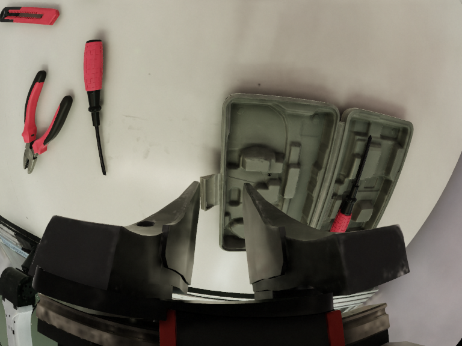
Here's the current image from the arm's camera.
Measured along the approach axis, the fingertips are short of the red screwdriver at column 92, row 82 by 90 millimetres.
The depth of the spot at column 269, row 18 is 159 millimetres.
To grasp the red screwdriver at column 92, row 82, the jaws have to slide left.
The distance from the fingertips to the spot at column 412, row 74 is 291 millimetres.
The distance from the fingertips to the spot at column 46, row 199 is 334 millimetres.
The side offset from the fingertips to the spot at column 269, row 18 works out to 45 millimetres to the right.
